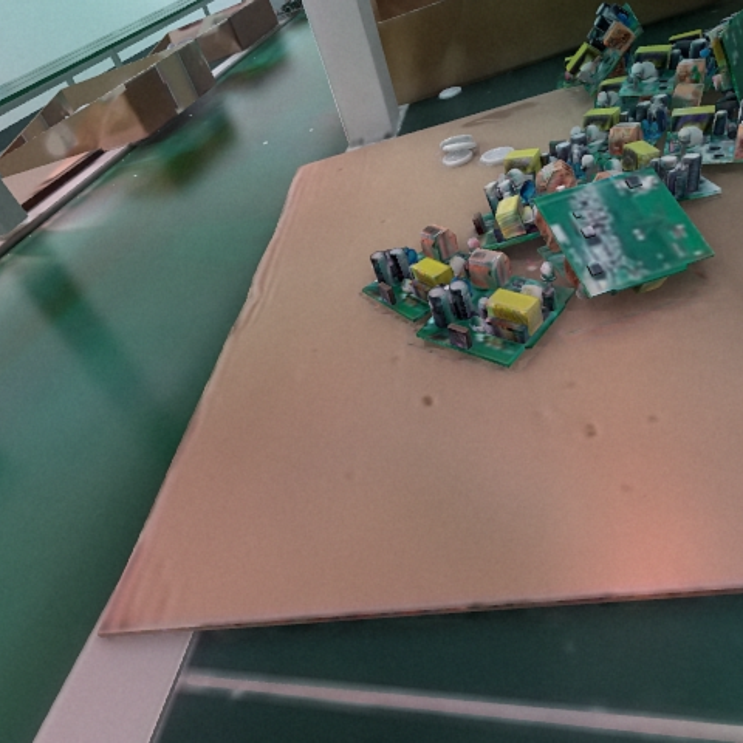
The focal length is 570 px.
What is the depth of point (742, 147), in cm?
25.4
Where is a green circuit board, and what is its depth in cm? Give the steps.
Location: (582, 223)
Edges: (592, 182), (653, 289)
Apparent span = √((653 − 592)² + (289 − 182)²) = 123 px
Physical span ≈ 4.7 cm
Depth = focal length × physical span ÷ apparent span = 570 × 4.7 ÷ 123 = 21.8 cm
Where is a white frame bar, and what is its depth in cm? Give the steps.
Location: (350, 89)
Edges: (326, 75), (385, 58)
Apparent span = √((385 − 326)² + (75 − 58)²) = 61 px
Physical span ≈ 4.7 cm
Depth = focal length × physical span ÷ apparent span = 570 × 4.7 ÷ 61 = 43.9 cm
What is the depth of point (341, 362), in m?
0.242
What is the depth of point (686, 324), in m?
0.196
